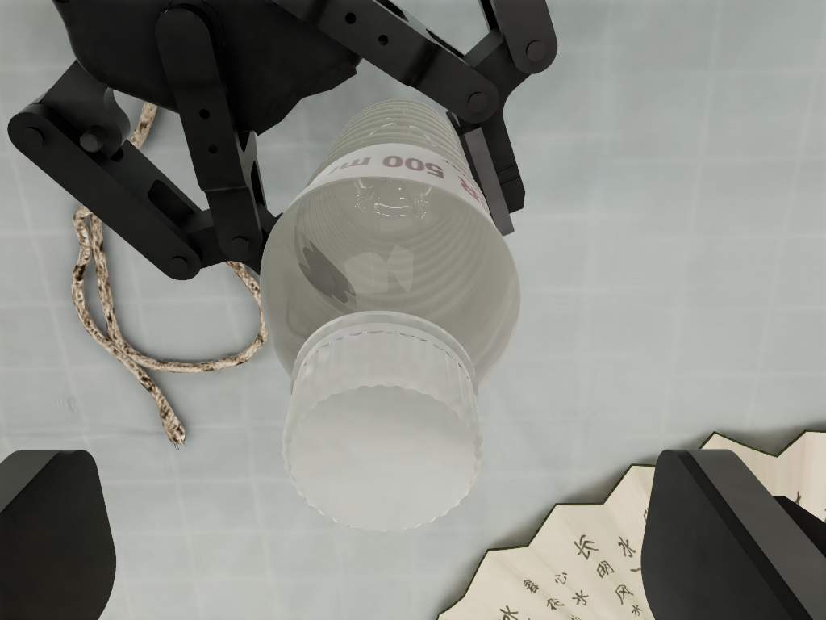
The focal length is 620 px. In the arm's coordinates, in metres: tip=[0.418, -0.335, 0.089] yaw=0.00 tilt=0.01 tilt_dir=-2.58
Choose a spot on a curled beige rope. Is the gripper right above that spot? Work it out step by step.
Curled beige rope: pixel (128, 360)
Where the gripper would land: (383, 450)
Error right in the picture: about -0.150 m
Error up in the picture: about -0.096 m (measured parallel to the ground, though from here the point appears above the landing spot)
Picture right, in the arm's axes = (cos(yaw), sin(yaw)) = (cos(0.00), sin(0.00)) = (1.000, 0.000)
Picture up, in the arm's axes = (-sin(yaw), cos(yaw)) = (0.000, 1.000)
Move = error right * picture right + error up * picture up = -0.150 * (1.000, 0.000) + (-0.096) * (0.000, 1.000) = (-0.150, -0.096) m
New position = tip + move = (0.418, -0.335) + (-0.150, -0.096) = (0.268, -0.431) m
Distance to move = sqrt((-0.150)^2 + (-0.096)^2) = 0.178 m
Lined up (within 0.02 m)? 0.178 >= 0.02, so no
